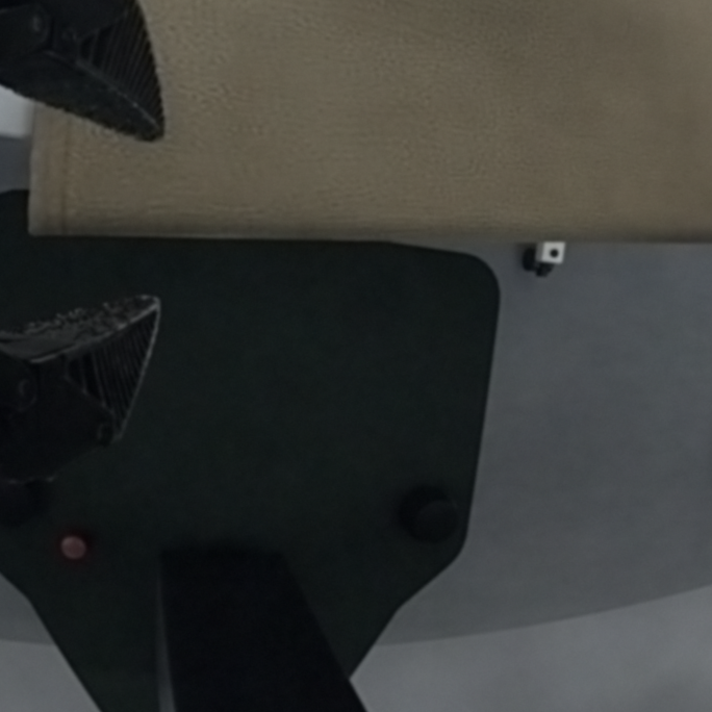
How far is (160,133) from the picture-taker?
180 millimetres

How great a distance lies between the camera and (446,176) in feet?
0.820

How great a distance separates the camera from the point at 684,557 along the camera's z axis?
1.410 metres

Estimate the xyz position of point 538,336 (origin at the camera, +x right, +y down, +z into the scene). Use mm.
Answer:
(329, -30, 1192)

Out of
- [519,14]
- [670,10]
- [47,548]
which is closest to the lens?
[519,14]

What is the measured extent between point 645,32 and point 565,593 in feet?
4.141

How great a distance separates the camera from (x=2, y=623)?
98.9 centimetres

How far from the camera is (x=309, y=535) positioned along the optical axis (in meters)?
0.771

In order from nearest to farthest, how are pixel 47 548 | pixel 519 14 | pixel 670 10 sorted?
pixel 519 14
pixel 670 10
pixel 47 548

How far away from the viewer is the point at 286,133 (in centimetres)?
23.0

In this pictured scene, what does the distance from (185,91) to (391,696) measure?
4.180ft

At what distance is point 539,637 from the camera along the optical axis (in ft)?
4.302

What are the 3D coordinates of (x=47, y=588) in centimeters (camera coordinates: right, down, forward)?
(-34.7, 27.4, 69.0)

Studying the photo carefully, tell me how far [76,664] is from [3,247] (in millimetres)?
488

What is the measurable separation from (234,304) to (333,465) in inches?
8.44

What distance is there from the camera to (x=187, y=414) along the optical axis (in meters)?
0.706

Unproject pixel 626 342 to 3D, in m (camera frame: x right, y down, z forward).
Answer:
(0.527, -0.015, 1.257)

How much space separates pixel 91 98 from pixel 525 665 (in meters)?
1.435

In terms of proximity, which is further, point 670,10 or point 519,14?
point 670,10

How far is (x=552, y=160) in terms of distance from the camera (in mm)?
263

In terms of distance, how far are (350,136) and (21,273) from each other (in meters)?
0.518
